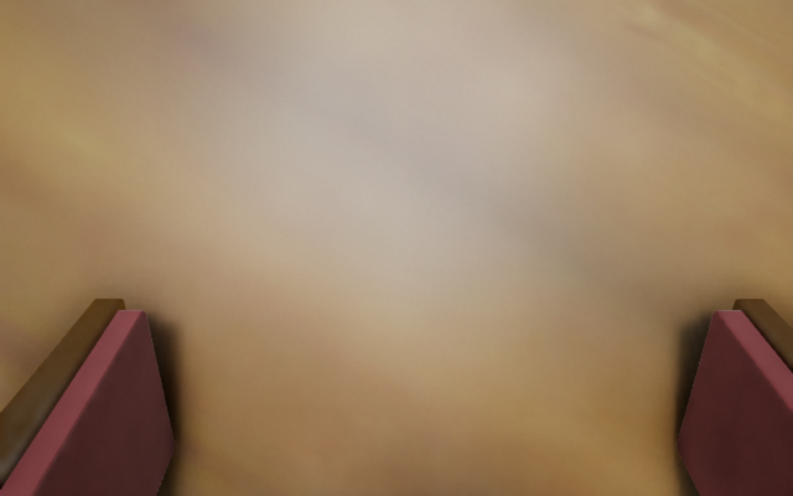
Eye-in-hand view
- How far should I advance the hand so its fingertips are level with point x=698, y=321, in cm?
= 0.9
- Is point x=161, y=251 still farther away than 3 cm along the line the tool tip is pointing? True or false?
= False.
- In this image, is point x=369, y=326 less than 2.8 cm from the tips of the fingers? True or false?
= True.
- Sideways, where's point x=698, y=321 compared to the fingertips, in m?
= right 0.038
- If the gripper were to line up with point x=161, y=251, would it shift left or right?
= left
